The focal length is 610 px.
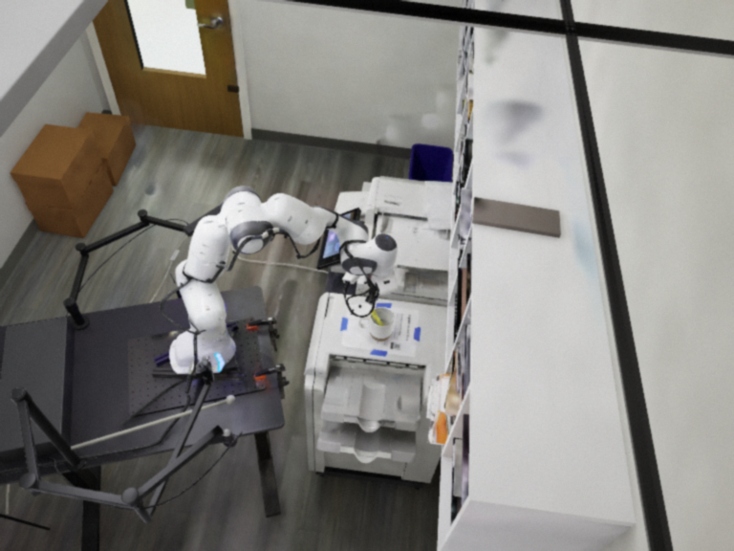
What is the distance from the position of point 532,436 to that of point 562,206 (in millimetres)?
695

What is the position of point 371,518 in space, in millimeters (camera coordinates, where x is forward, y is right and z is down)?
(2863, 20, 1146)

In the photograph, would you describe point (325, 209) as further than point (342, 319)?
No

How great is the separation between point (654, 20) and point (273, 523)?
2.500 meters

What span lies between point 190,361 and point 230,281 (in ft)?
5.421

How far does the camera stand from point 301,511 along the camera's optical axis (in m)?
2.865

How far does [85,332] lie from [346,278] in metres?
1.006

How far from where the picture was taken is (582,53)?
1.914 metres

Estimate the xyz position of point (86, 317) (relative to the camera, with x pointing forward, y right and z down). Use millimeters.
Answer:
(2254, -1040, 154)

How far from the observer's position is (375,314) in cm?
222.9

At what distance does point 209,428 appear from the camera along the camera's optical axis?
6.644ft

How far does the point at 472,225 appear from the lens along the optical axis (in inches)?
63.34

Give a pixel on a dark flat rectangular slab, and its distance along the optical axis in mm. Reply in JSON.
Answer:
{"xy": [519, 221], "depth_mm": 1594}

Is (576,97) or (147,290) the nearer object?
(576,97)

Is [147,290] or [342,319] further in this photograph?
[147,290]

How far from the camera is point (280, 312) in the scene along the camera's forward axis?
3.561 meters

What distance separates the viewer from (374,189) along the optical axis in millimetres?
2599

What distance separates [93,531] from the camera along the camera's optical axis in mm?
2683
